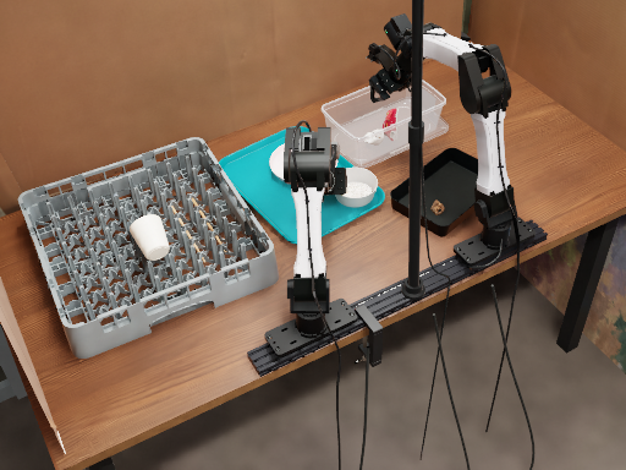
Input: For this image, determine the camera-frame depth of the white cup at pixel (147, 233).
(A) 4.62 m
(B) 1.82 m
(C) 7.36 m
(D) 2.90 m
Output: B
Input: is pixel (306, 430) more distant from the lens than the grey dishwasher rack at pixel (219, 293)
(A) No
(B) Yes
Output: B
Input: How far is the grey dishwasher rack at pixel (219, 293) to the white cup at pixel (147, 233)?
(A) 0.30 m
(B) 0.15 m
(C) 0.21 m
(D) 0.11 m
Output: C
